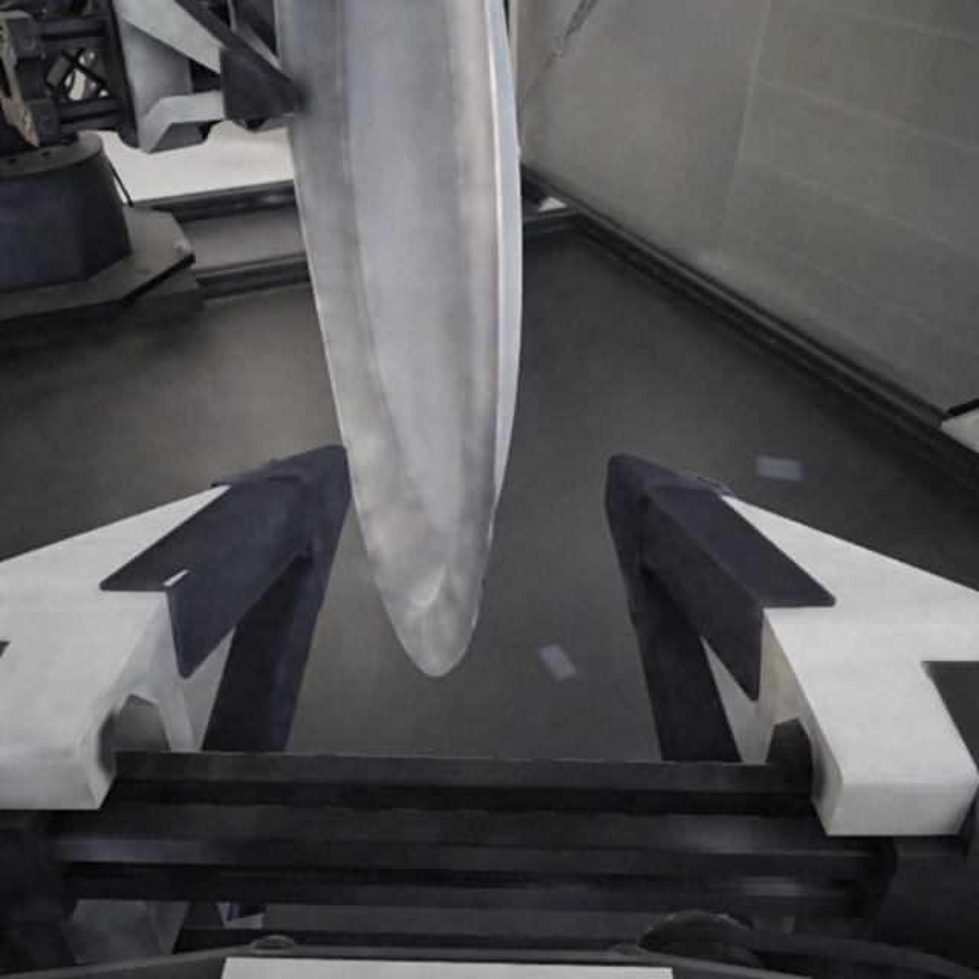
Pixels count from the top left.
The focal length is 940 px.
Along the approach vector, what's the offset from the TCP to the white plate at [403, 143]?
~5.0 inches
How far in front of the tool tip does the spot at [617, 673] sit along the approach axis, ignoring sideways offset?
~5.6 inches
State the lateral offset of the white plate with respect to the gripper tips.
left: 1.0 inches
